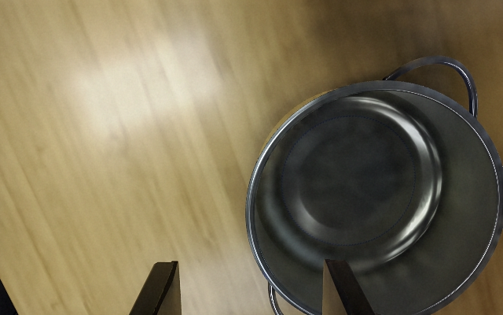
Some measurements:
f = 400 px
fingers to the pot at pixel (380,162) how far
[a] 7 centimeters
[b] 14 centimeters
b
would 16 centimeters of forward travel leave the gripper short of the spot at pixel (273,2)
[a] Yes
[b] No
b
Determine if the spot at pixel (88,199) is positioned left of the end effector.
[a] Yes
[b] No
a
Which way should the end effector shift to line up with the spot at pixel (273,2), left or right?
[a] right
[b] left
a
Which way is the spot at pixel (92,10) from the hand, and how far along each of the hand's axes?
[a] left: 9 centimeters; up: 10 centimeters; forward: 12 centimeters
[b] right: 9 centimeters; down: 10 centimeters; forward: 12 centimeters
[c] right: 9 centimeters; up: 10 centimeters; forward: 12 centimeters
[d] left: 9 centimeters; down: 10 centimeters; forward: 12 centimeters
a
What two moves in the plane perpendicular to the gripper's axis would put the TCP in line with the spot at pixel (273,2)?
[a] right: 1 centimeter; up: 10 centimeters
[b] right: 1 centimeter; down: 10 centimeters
a
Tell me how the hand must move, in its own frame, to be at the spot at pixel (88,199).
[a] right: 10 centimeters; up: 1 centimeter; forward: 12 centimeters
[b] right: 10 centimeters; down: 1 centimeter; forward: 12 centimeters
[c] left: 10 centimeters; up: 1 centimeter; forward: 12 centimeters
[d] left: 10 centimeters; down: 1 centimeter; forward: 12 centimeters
d
